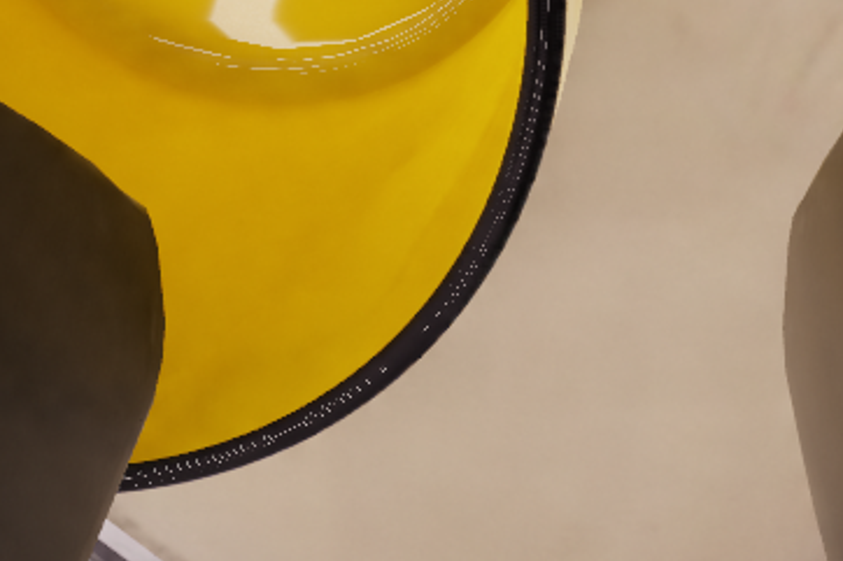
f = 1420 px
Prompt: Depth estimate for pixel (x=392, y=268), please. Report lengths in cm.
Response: ~12.3 centimetres.

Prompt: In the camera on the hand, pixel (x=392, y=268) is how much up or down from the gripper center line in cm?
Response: 2.8 centimetres down.

